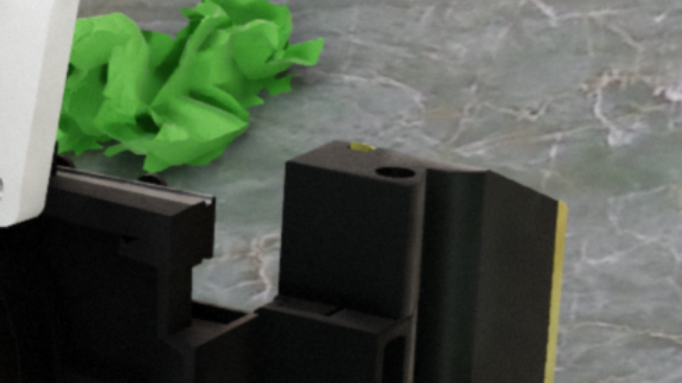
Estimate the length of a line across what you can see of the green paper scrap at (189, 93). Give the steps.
True size ~ 3.1 cm
Edges: (180, 30), (200, 165)
Apparent size = sqrt((200 - 180)**2 + (165 - 30)**2) = 136 px
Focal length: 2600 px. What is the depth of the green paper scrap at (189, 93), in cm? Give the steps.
Distance from the camera = focal length * true size / apparent size = 2600 * 3.1 / 136 = 59.3 cm
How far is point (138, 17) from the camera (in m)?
0.651
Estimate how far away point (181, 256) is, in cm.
35.4
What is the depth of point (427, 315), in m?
0.375
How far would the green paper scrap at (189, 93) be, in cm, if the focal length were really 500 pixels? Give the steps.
Distance from the camera = focal length * true size / apparent size = 500 * 3.1 / 136 = 11.4 cm
